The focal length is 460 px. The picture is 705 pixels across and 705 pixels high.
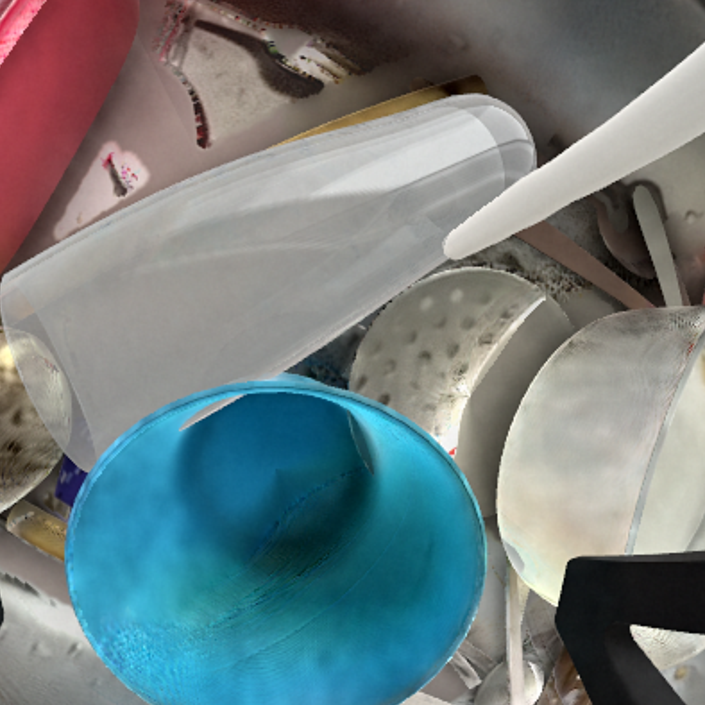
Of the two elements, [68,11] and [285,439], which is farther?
[285,439]

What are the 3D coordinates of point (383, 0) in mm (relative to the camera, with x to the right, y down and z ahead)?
(19, -146, 154)

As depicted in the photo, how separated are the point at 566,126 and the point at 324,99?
10.4 cm

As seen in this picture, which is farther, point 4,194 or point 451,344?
point 451,344

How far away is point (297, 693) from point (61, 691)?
116mm

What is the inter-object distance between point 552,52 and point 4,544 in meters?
0.306

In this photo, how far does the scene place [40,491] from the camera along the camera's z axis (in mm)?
151

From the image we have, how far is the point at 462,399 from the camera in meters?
0.171

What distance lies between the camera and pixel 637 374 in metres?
0.113

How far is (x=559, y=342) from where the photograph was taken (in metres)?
0.172

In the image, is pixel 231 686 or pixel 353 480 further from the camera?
pixel 353 480

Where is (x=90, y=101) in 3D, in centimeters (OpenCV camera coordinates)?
(-9.3, -9.0, 12.8)

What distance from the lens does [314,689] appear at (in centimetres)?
9.5

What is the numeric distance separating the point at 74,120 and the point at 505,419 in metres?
0.196

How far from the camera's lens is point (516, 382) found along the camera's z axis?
0.575 ft

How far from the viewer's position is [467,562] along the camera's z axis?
9.0 centimetres

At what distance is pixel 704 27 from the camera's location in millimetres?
96
